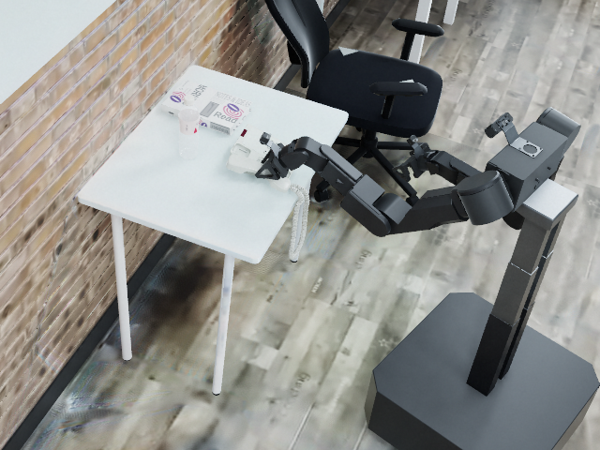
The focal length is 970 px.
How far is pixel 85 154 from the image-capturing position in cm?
292.9

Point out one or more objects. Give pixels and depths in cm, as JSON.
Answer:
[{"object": "white coiled phone cord", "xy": [304, 222], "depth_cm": 313.1}, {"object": "clear plastic water bottle", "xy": [190, 142], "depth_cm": 306.1}, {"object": "office chair", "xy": [382, 94], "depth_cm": 370.9}, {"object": "white telephone handset", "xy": [251, 165], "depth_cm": 294.3}]

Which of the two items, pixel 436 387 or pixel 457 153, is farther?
pixel 457 153

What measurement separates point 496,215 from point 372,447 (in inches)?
44.25

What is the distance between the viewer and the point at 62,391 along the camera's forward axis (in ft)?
10.888

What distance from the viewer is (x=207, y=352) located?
11.522 feet

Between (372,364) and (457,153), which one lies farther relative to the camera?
(457,153)

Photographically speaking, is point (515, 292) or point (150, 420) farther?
point (150, 420)

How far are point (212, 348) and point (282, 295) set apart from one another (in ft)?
1.244

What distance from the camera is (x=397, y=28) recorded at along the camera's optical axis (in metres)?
4.059

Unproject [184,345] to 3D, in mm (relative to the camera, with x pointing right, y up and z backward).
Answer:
(-422, -439, -3523)

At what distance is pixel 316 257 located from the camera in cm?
391.9

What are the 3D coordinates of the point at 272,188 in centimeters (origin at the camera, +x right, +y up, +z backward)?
(-8.7, 11.4, -304.9)

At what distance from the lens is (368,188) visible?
2819mm

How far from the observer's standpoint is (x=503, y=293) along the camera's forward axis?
9.484 ft

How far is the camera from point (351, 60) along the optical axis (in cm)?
411.7

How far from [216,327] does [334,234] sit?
0.711 metres

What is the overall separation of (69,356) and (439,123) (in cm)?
220.4
